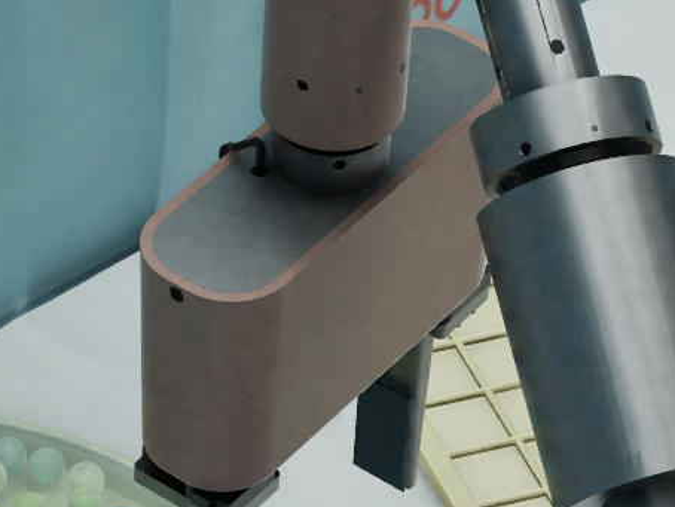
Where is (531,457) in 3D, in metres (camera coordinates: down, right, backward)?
(0.075, 0.071, -1.688)

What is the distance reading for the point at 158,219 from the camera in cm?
136.0

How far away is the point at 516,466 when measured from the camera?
1687 millimetres

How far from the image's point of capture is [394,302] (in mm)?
1414

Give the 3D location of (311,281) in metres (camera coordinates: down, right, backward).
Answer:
(0.008, -0.008, -1.356)

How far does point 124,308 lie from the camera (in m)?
1.75

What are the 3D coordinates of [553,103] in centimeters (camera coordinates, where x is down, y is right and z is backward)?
(-4.1, 5.9, -125.4)

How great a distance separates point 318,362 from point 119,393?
0.34m

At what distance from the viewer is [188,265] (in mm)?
1346

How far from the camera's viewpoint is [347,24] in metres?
1.32

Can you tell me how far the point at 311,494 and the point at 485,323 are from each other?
0.375 feet

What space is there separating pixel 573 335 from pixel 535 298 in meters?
0.02

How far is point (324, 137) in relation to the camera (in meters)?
1.35

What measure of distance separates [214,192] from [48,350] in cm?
37.4

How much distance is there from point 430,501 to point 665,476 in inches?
17.85

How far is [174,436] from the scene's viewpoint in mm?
1383

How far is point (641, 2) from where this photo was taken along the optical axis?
1.92 m

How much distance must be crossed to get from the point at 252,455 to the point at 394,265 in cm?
7.4
